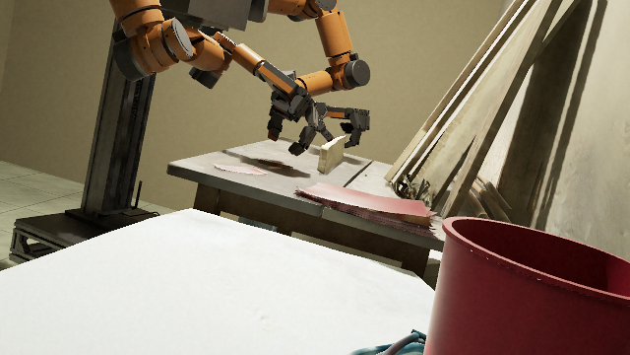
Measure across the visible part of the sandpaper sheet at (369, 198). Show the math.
True span ~ 26.1 cm
Edge pixels: (314, 185), (426, 213)
Span in the image = sqrt((426 - 314)**2 + (213 - 185)**2) = 115 px
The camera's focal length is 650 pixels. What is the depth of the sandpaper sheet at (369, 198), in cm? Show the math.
Depth = focal length * true span / span in the image = 650 * 26.1 / 115 = 147.5 cm
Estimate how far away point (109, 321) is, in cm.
74.6
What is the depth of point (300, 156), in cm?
202.9
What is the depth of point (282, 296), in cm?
96.3
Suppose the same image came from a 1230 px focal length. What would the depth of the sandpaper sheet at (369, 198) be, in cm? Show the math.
Depth = focal length * true span / span in the image = 1230 * 26.1 / 115 = 279.2 cm
